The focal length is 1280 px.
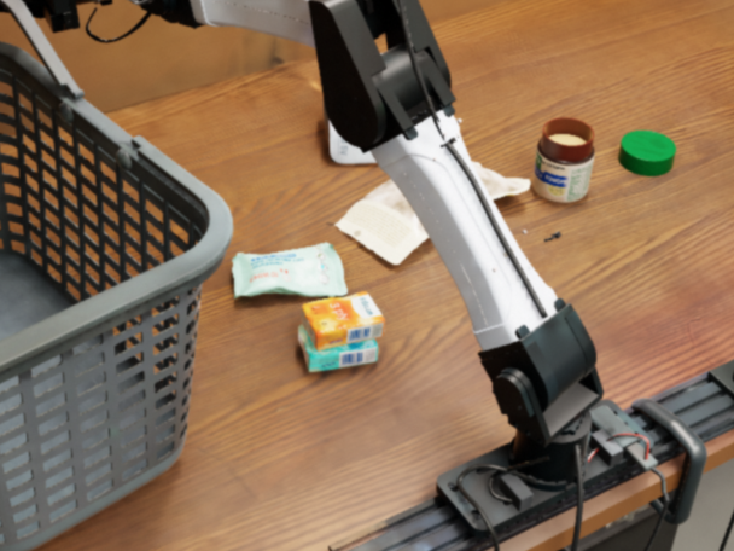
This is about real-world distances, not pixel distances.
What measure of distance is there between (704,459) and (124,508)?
52.4 cm

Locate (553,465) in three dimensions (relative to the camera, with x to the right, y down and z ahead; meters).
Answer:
(0.160, 0.163, 1.102)

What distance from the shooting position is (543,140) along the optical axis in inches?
58.13

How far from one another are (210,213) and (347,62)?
0.161 meters

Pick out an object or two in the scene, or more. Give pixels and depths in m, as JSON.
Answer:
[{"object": "mint green wipes pack", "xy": [298, 265], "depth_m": 1.373}, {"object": "orange tissue pack", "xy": [337, 315], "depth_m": 1.269}]

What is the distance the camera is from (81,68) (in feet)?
5.151

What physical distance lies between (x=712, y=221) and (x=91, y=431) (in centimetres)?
79.9

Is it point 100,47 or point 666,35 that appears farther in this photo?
point 666,35

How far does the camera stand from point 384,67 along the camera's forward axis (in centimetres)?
102.8

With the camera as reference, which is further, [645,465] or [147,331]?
[645,465]

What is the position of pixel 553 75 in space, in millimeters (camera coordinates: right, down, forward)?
(252, -270, 1731)

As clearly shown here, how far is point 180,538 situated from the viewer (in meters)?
1.118

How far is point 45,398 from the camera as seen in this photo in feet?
3.167

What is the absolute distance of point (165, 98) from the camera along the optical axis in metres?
1.654

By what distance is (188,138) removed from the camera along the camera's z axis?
158.6 cm

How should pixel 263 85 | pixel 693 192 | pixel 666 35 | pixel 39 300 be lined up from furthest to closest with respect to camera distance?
1. pixel 666 35
2. pixel 263 85
3. pixel 693 192
4. pixel 39 300

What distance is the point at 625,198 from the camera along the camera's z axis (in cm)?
152.1

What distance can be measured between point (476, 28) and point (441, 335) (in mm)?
650
